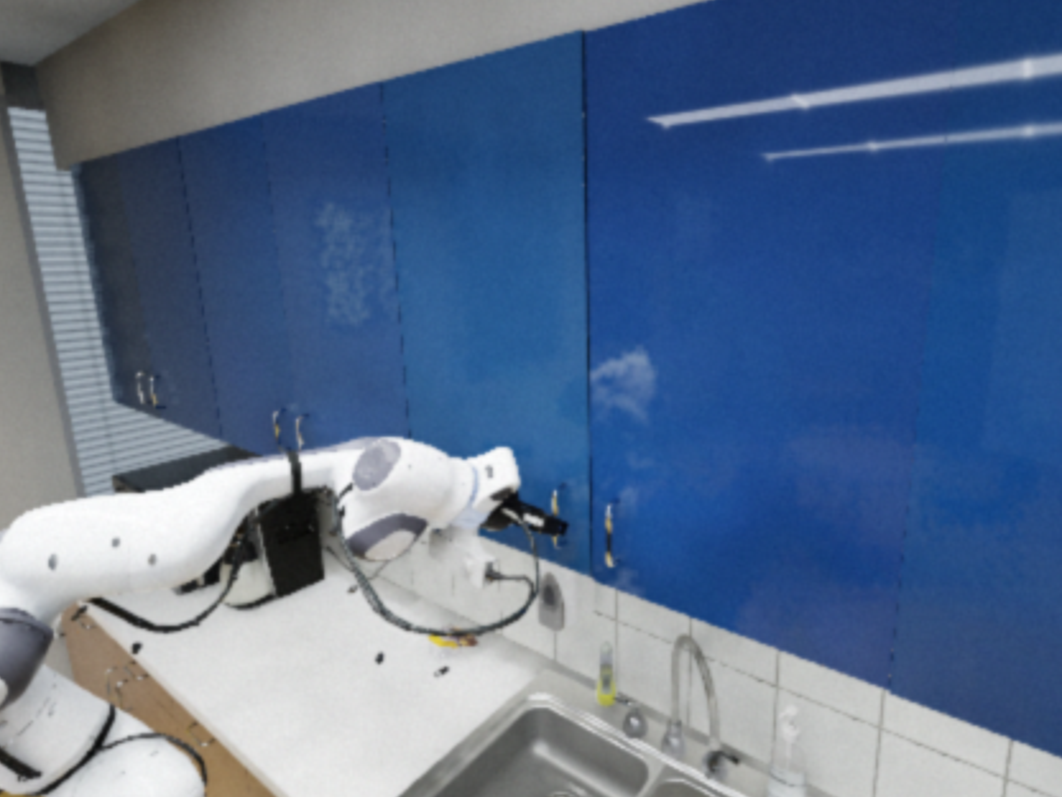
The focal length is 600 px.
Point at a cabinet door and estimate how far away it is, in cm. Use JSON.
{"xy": [795, 233], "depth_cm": 71.2}
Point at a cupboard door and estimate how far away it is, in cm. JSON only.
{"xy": [243, 192], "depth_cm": 142.2}
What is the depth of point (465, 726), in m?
1.422
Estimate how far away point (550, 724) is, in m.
1.489
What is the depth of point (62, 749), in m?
0.700
